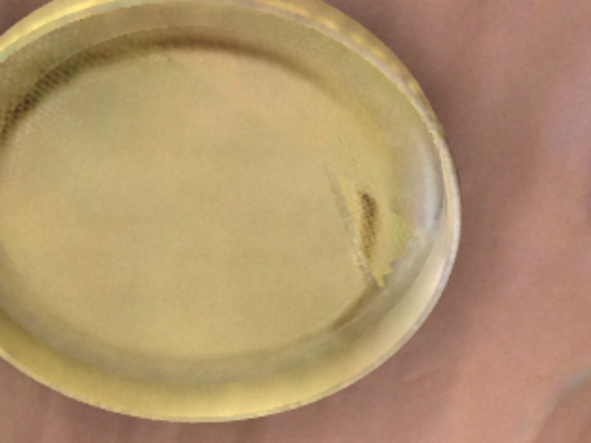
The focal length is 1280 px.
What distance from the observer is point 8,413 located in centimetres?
19.8

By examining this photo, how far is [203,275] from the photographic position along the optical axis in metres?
0.179

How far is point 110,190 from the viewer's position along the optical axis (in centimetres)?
16.9

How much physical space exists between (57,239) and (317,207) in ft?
0.117

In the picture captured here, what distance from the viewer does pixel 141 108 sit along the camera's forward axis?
0.162 m

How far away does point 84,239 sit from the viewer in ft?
0.571

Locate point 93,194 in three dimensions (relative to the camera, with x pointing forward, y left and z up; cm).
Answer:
(17.0, 2.7, 0.4)

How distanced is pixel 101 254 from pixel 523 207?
0.059 m

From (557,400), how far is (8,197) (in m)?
0.090

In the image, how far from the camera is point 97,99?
161 millimetres

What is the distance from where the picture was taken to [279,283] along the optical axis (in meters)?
0.180

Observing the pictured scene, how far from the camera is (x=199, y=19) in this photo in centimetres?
15.5

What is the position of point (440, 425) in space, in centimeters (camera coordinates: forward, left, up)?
(20.2, -2.3, -3.2)

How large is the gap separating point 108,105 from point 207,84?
1.3cm
